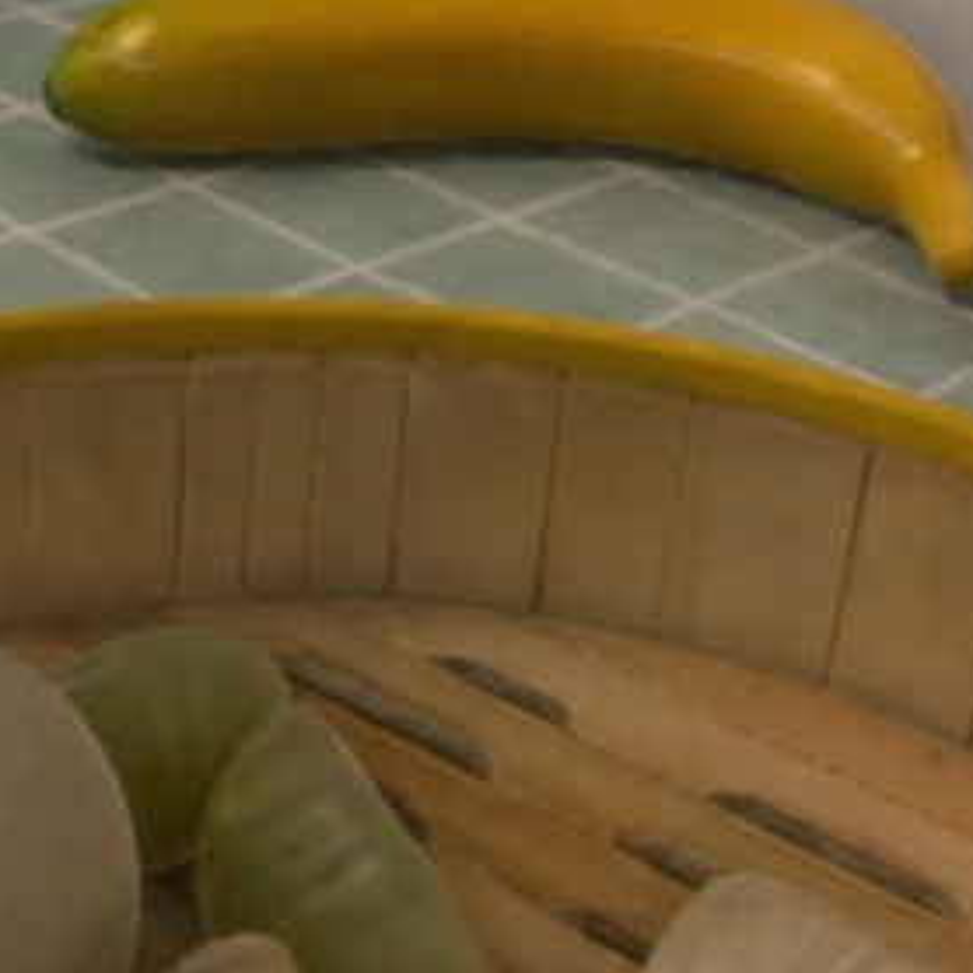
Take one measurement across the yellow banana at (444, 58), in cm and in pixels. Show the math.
Real size: about 16.3 cm
Endpoints: (119, 3), (972, 148)
Size in the image = sqrt((972 - 119)^2 + (148 - 3)^2) = 865 px
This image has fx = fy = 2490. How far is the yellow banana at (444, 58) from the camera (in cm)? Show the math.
Depth = focal length * real size / size in the image = 2490 * 16.3 / 865 = 46.9 cm
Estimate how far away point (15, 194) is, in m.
0.470
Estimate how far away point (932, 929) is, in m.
0.254
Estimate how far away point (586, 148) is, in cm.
51.1
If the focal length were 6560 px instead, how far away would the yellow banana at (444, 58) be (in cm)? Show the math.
Depth = focal length * real size / size in the image = 6560 * 16.3 / 865 = 123.6 cm
